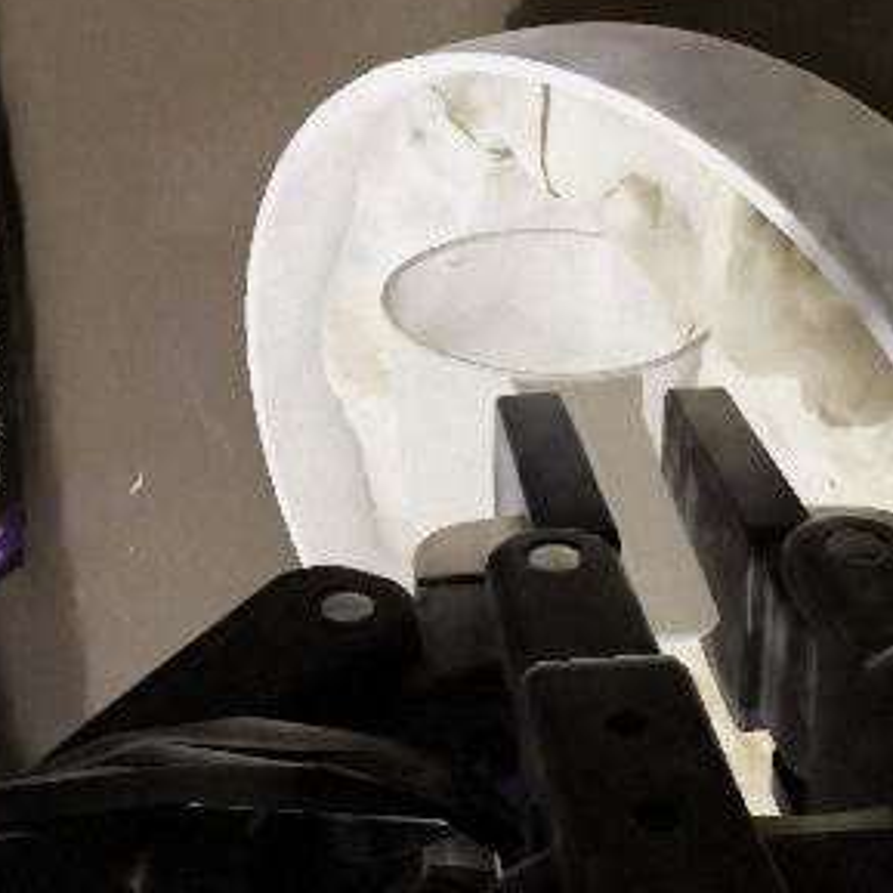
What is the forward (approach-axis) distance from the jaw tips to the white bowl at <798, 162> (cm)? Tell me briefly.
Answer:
1.9 cm along the approach axis.
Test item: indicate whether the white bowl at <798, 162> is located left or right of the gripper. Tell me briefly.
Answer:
Looks like right.
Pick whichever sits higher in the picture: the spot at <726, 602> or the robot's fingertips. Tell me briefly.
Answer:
In the picture, the robot's fingertips appear higher than the spot at <726, 602>.
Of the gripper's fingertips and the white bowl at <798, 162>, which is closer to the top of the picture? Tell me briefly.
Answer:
The white bowl at <798, 162> is nearer the top of the picture than the gripper's fingertips.
